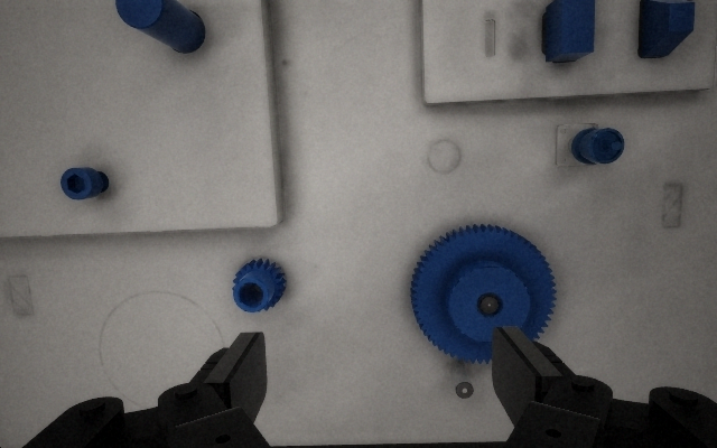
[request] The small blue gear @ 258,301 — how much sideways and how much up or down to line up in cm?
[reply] 5.1 centimeters to the left, then 0.2 centimeters up.
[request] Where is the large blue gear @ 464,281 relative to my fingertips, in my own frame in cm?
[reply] 3.6 centimeters to the right, then 1.4 centimeters up, then 4.1 centimeters forward.
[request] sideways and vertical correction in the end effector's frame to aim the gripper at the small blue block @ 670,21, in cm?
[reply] 10.6 centimeters to the right, then 11.3 centimeters up.
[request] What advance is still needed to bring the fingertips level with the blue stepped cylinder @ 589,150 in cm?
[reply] 3.3 centimeters.
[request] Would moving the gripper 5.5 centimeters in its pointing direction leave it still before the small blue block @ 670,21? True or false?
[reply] False.
